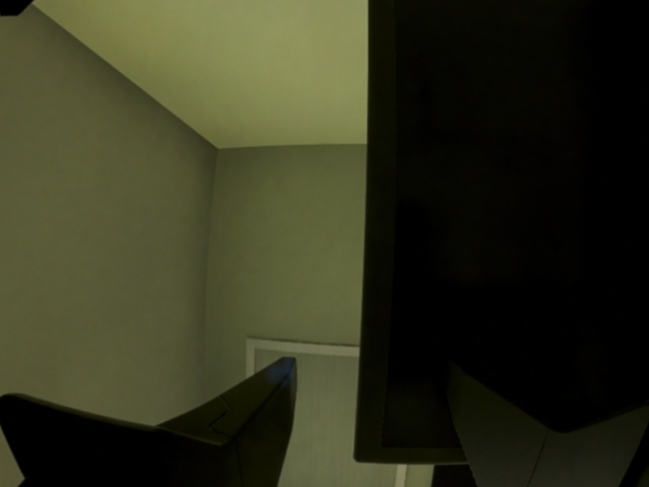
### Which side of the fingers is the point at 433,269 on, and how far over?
Right: 0.018 m.

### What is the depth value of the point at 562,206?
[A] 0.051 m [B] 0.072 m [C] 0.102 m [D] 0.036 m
C

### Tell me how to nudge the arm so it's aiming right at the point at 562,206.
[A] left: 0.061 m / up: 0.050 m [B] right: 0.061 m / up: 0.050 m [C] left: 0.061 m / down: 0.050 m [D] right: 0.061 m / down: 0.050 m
B

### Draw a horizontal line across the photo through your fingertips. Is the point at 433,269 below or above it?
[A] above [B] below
A

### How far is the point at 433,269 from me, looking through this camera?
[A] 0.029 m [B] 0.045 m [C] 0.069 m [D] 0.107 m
D

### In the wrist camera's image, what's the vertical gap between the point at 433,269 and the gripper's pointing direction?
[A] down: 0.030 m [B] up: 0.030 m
B

